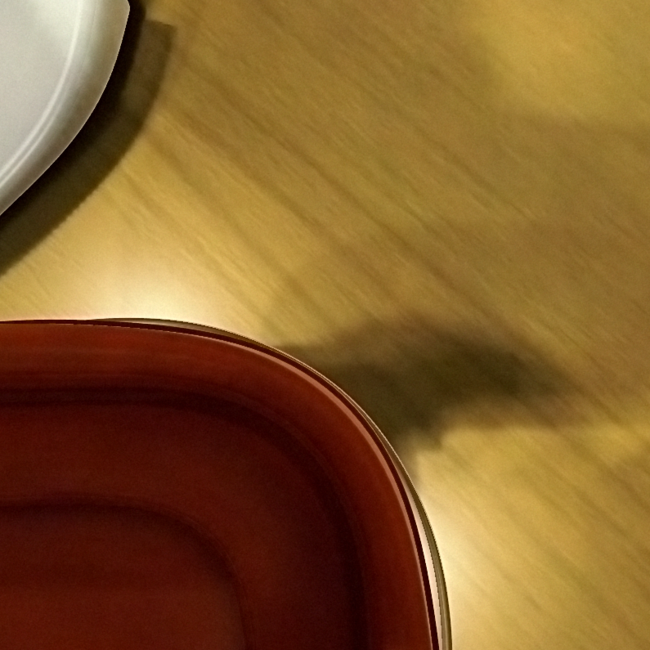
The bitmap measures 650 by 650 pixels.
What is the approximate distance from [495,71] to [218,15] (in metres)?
0.086

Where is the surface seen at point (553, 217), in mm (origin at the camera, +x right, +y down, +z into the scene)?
(67, -32, 180)

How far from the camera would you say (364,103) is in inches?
7.35

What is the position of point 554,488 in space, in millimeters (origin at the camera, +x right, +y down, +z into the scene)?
(66, 47, 175)

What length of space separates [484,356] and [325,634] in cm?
11.4

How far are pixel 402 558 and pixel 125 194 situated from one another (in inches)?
5.97

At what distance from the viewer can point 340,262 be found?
0.604 ft

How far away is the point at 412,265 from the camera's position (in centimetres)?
18.2

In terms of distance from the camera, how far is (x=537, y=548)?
0.174 metres

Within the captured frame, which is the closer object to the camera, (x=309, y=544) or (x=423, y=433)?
(x=309, y=544)

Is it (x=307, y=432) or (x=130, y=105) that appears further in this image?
(x=130, y=105)

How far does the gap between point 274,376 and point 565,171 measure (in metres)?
0.138

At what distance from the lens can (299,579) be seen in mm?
80

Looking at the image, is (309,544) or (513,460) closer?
(309,544)

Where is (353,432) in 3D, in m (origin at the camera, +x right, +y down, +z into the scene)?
(0.004, 0.014, 0.077)

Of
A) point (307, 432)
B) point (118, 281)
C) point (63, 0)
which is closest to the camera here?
point (307, 432)

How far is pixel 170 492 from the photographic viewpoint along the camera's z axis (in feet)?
0.267

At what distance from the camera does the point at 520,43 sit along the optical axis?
184 millimetres

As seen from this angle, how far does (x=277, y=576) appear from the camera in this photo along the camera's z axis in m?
0.080

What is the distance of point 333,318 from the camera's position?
7.22 inches

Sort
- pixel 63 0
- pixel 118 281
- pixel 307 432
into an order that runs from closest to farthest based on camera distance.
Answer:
pixel 307 432 → pixel 63 0 → pixel 118 281

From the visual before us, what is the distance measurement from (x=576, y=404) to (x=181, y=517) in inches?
5.15
